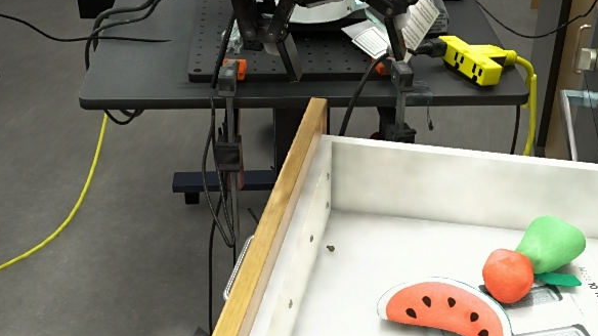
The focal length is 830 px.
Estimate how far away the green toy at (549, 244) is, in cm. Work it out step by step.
Physical size ~ 7.1 cm
Opposite edges: (546, 282), (553, 216)
Size in the image = sqrt((553 - 546)**2 + (282 - 216)**2) = 66 px
Distance = focal length * physical size / size in the image = 830 * 7.1 / 66 = 89.3 cm
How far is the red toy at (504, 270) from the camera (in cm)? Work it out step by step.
Physical size ~ 5.1 cm
Opposite edges: (489, 256), (526, 292)
Size in the image = sqrt((526 - 489)**2 + (292 - 256)**2) = 52 px
Distance = focal length * physical size / size in the image = 830 * 5.1 / 52 = 81.4 cm
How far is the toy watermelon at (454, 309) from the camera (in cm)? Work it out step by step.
Physical size ~ 12.1 cm
Opposite edges: (388, 290), (510, 325)
Size in the image = sqrt((510 - 388)**2 + (325 - 290)**2) = 127 px
Distance = focal length * physical size / size in the image = 830 * 12.1 / 127 = 79.1 cm
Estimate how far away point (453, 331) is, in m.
0.788
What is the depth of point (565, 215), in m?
0.946
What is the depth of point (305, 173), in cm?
85.7
